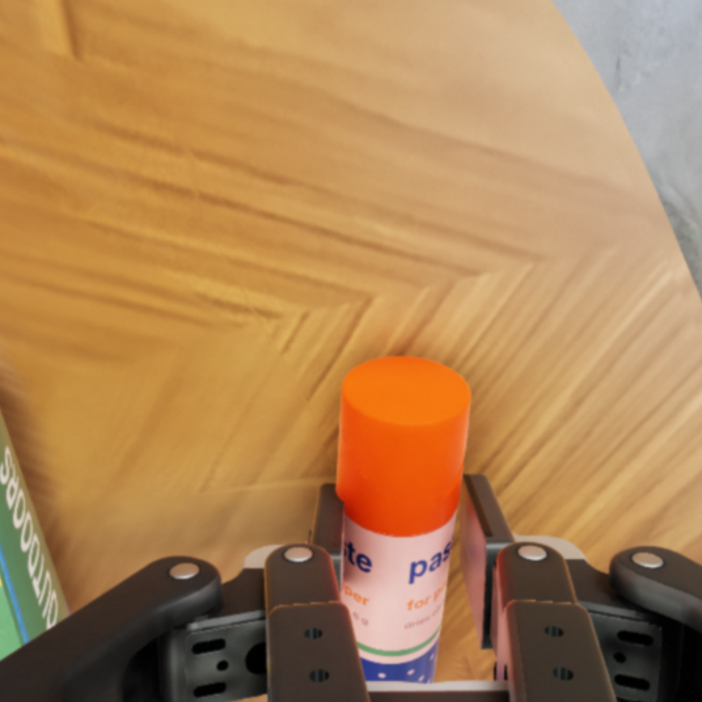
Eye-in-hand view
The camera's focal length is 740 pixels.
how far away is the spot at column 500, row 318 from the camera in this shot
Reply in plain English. It's 6.5 in away.
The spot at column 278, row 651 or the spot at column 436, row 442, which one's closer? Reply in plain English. The spot at column 278, row 651 is closer to the camera.
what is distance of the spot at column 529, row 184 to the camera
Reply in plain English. Its depth is about 5.9 in.
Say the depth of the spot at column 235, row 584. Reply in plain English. Maybe 5.2 in.
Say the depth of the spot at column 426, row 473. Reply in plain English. 5.9 in.
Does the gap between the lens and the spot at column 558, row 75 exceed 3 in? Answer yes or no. Yes
